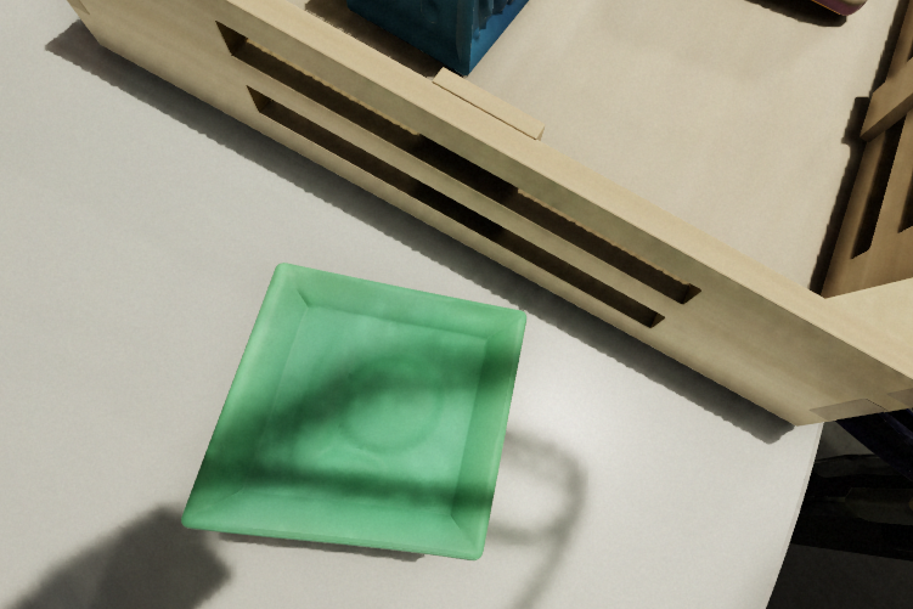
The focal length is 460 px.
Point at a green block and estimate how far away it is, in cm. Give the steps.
Pixel: (338, 366)
Edge pixels: (228, 393), (503, 445)
Size in pixels = √((503 - 228)² + (445 - 393)²) = 280 px
Physical size ≈ 5.3 cm
Distance = focal length × physical size / size in pixels = 460 × 5.3 / 280 = 8.7 cm
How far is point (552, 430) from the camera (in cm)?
14.9
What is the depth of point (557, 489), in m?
0.144
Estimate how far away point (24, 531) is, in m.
0.119
